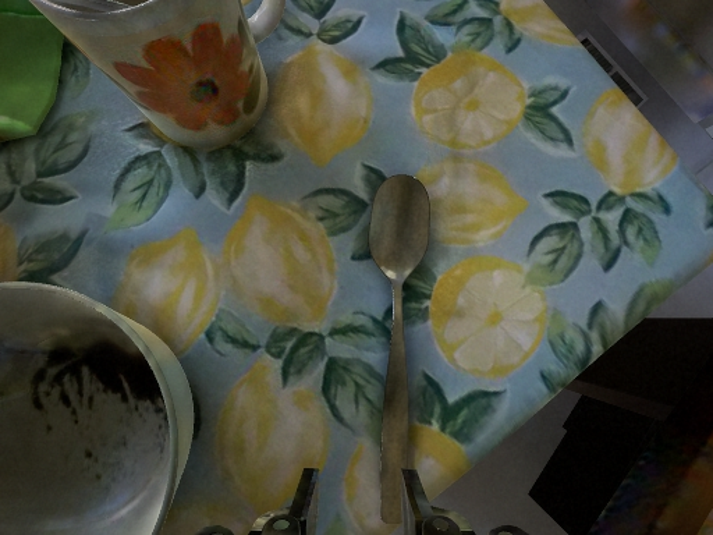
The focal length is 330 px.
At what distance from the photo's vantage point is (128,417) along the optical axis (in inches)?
7.59

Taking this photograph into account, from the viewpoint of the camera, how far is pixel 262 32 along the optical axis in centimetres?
21.4

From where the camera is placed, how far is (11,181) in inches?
8.42

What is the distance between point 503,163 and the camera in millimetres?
227

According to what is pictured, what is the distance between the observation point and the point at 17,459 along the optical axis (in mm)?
183

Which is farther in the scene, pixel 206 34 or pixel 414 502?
pixel 206 34

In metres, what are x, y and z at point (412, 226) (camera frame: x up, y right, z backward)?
(0.026, 0.036, -0.211)

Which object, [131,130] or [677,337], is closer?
[131,130]

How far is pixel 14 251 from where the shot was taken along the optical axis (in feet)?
0.682

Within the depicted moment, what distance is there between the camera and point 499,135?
0.756 feet

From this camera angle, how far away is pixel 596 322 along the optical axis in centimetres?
21.4

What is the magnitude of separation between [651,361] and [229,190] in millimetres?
480

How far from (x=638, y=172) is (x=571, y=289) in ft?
0.320

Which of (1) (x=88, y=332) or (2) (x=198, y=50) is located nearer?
(2) (x=198, y=50)

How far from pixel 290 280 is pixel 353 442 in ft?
0.345

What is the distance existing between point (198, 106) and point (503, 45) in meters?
0.215

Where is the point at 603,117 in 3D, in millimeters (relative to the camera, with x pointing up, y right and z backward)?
(106, 176, -235)

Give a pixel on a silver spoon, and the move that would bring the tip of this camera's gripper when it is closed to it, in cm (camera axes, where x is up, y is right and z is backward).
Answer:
[404, 205], offset (13.9, 2.8, -6.0)
